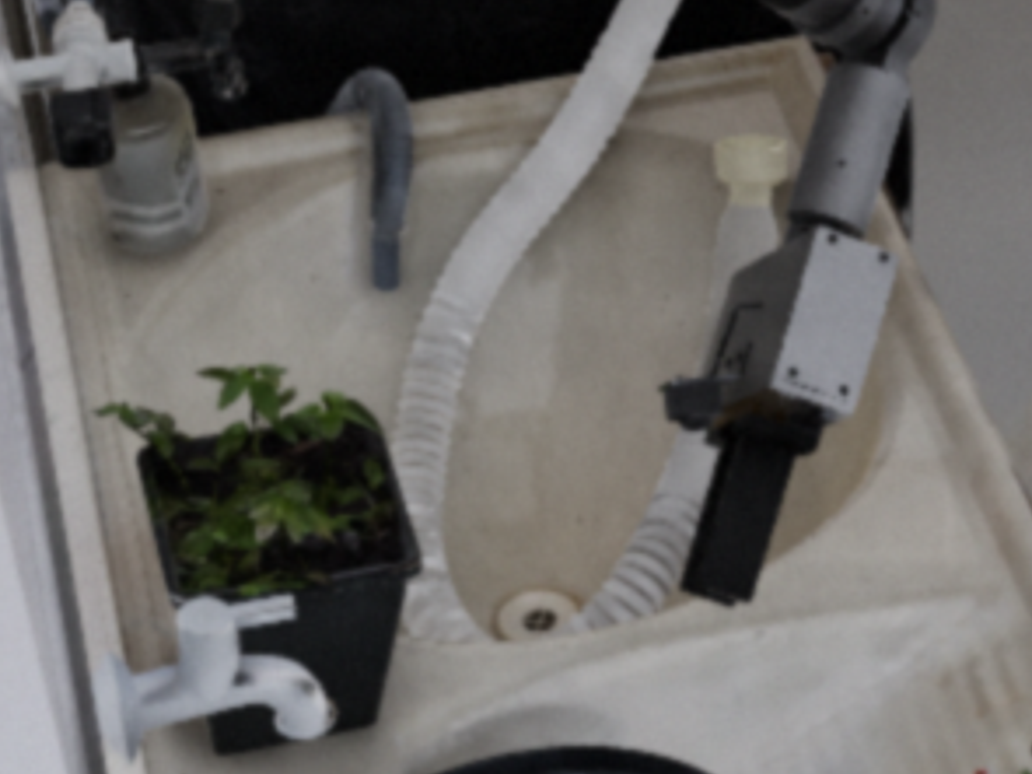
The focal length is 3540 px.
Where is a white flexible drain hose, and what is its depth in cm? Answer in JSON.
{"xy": [418, 478], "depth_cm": 241.1}
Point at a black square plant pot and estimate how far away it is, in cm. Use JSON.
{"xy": [355, 572], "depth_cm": 194.3}
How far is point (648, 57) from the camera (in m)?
2.433
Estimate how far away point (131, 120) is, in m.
2.330
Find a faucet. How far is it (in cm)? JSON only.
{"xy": [295, 709], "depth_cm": 168.2}
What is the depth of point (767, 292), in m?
1.749
